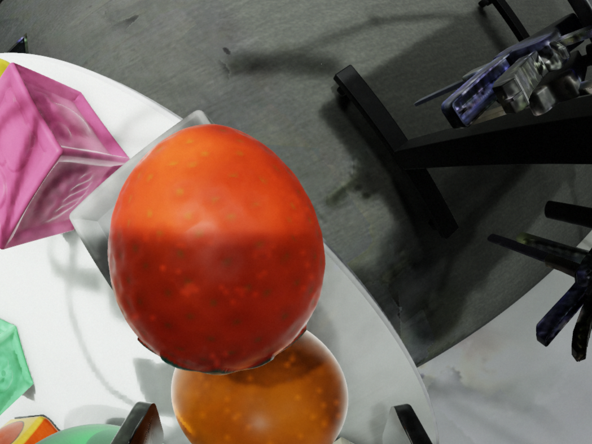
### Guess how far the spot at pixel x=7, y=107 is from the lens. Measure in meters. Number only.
0.06

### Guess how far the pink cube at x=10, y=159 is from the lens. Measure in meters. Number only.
0.07

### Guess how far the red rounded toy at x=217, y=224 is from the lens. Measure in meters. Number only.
0.04

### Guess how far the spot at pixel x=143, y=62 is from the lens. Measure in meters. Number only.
0.77

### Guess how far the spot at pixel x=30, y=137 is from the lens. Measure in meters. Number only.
0.07

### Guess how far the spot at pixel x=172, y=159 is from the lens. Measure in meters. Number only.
0.04

